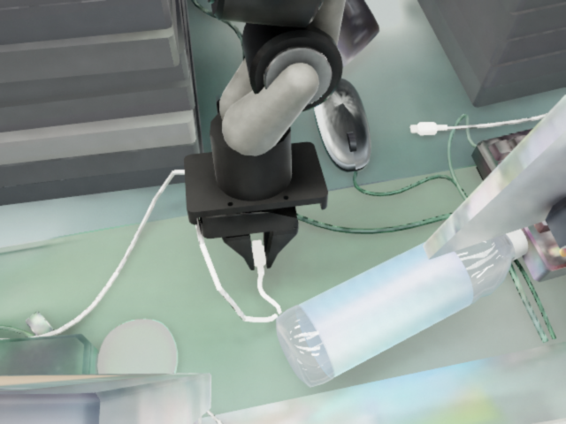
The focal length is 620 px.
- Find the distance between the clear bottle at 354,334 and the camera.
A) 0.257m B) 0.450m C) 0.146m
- B
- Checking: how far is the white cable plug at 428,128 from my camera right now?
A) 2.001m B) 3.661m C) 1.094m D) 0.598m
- D
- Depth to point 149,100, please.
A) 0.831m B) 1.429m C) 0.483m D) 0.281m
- C
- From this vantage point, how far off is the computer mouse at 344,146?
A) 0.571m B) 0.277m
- A
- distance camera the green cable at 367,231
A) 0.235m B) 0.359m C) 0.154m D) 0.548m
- D
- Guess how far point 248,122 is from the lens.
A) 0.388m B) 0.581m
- A
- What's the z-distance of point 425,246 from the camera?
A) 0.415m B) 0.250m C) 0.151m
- A
